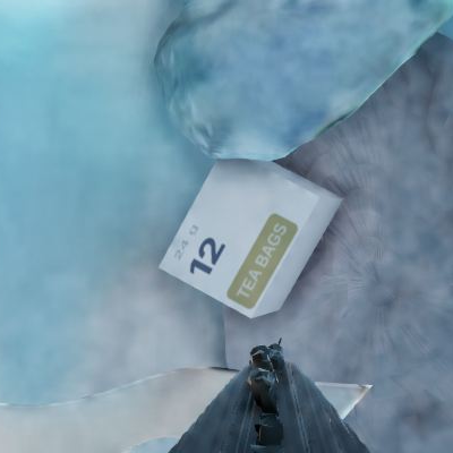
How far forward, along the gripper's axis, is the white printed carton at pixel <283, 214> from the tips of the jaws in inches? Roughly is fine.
6 inches.
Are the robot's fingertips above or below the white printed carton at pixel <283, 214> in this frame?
Below.
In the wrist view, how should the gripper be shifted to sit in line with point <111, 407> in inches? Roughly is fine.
Left: 2 inches, down: 2 inches.
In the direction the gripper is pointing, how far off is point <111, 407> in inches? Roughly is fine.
3 inches.
